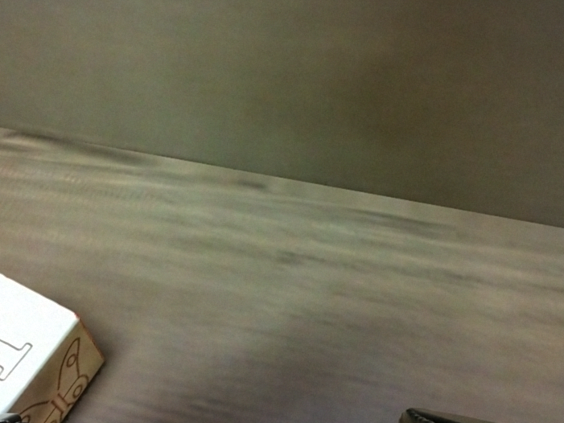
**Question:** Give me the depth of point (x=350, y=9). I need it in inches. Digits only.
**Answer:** 5.1

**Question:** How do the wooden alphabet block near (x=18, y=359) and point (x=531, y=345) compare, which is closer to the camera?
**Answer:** wooden alphabet block near (x=18, y=359)

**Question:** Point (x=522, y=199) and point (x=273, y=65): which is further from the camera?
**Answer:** point (x=522, y=199)

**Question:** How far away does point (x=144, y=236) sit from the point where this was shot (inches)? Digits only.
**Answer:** 6.3

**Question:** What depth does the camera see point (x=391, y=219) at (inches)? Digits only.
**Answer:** 6.8

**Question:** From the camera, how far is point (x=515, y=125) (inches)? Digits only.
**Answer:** 5.9

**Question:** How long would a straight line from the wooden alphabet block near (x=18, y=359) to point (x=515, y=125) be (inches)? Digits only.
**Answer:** 5.8

